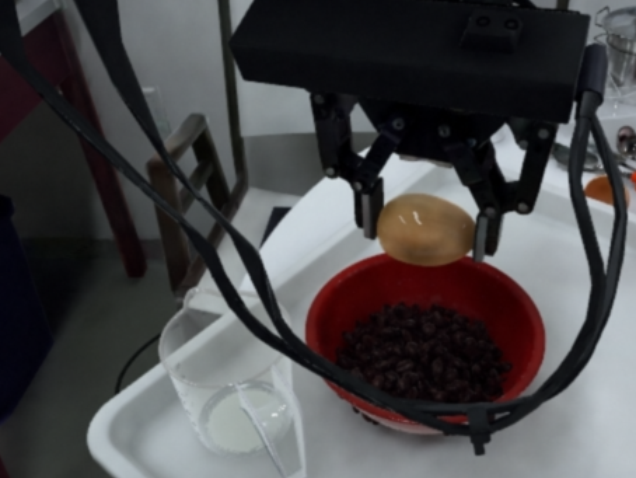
[INFO] camera depth of the spot at column 160, row 310: 164.6 cm
[INFO] distance camera to the egg at column 441, row 240: 38.6 cm
[INFO] farther object (the clear plastic pitcher at column 251, row 393 | the metal utensil at column 624, row 142): the metal utensil
